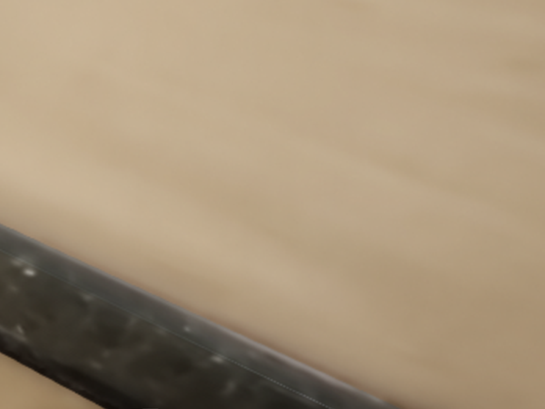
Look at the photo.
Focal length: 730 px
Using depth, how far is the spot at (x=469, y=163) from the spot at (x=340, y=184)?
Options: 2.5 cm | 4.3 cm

4.3 cm

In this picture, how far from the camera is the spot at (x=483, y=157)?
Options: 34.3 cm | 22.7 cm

22.7 cm

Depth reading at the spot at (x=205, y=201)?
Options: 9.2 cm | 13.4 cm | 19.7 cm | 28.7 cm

28.7 cm

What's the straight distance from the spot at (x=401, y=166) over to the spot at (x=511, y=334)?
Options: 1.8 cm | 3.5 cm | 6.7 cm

6.7 cm

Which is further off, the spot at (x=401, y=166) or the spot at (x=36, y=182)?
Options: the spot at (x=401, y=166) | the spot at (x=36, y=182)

the spot at (x=36, y=182)

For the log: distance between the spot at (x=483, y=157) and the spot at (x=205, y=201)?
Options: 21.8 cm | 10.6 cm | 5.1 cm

10.6 cm

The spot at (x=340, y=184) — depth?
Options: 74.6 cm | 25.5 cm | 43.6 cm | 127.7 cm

25.5 cm

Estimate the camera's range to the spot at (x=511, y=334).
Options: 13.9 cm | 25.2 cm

25.2 cm

